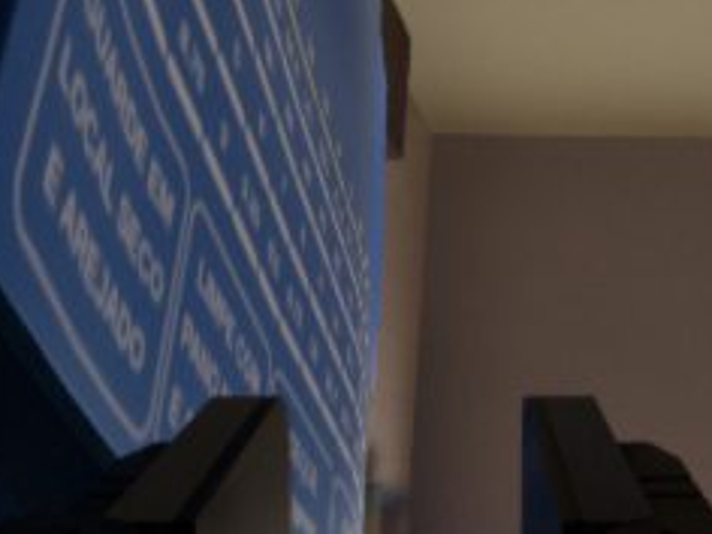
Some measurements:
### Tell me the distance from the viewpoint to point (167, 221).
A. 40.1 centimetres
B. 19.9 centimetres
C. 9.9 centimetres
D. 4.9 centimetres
B

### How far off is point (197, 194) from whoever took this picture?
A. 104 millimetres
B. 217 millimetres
B

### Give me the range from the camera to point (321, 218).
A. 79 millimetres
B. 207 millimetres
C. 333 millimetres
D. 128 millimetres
C

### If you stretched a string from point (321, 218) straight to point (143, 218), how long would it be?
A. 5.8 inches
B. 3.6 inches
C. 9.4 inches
A

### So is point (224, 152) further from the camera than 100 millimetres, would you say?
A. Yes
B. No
A

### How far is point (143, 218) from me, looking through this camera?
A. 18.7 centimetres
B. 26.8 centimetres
A

